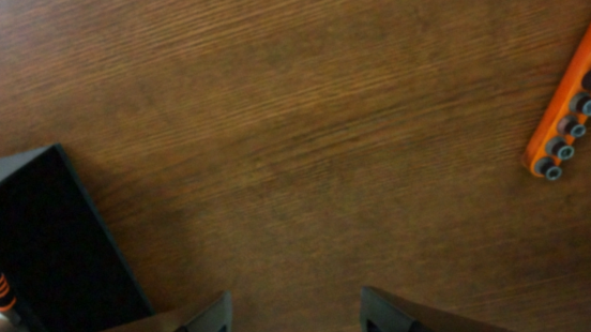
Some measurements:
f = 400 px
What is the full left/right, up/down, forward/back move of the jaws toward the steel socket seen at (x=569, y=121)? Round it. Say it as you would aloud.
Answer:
Right by fifteen centimetres, up by six centimetres and forward by nine centimetres.
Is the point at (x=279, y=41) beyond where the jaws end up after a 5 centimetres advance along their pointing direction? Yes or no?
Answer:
Yes.
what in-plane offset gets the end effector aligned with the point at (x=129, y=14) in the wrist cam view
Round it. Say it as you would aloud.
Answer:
Left by nine centimetres and up by eleven centimetres.
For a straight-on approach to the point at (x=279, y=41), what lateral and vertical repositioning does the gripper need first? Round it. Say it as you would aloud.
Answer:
Left by one centimetre and up by ten centimetres.
